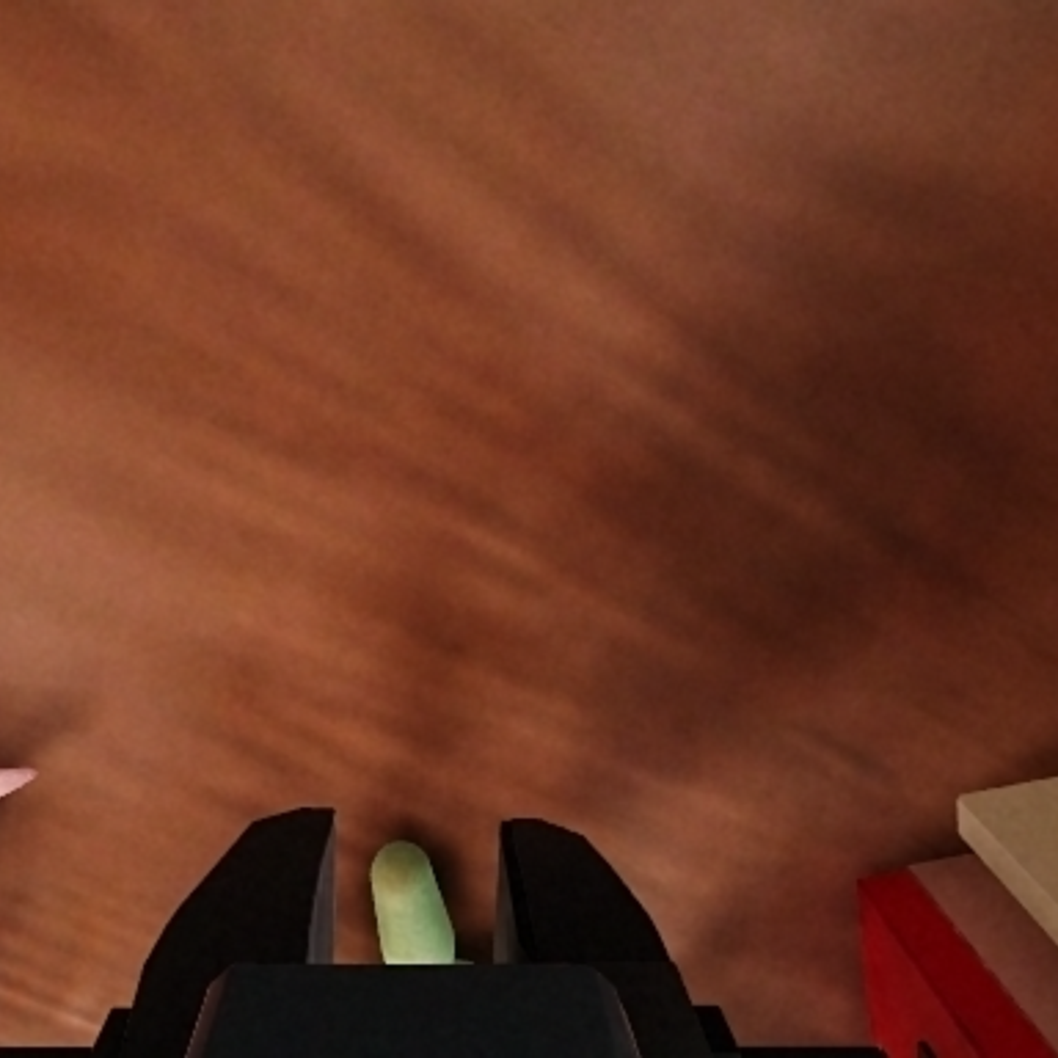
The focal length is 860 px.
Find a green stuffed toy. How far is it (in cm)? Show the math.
Pixel: (403, 916)
Opposite edges: (377, 926), (442, 898)
Span in pixels = √((442 - 377)² + (926 - 898)²) = 71 px
Physical span ≈ 1.2 cm
Distance = focal length × physical span / span in pixels = 860 × 1.2 / 71 = 14.5 cm
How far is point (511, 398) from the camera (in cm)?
12.8
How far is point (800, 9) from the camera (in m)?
0.112
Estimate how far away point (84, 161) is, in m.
0.117
